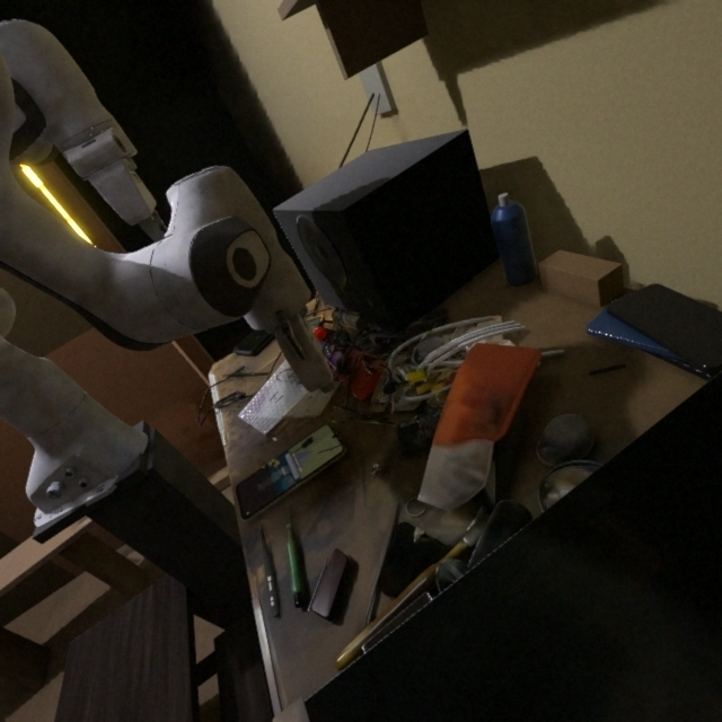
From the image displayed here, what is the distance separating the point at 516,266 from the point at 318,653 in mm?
595

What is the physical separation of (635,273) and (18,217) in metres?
0.79

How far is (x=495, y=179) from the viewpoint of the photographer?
0.82 meters

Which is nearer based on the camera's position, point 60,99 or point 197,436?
point 60,99

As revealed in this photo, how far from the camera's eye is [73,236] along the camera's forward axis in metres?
0.37

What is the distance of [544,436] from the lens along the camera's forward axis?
42.2 centimetres

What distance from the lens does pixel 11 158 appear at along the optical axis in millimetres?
534

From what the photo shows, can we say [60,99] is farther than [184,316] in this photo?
Yes

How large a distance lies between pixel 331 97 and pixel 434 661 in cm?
140.9

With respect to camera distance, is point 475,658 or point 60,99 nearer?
point 475,658

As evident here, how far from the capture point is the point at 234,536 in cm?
89.7

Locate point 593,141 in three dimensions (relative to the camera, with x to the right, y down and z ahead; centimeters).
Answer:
(33.9, -32.0, 59.4)

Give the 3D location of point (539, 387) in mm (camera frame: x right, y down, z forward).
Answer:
(222, 33, 507)

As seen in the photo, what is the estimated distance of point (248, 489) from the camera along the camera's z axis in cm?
57.3

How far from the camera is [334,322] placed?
80.9 cm

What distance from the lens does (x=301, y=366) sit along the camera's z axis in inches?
18.23

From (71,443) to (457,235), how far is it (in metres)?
0.75
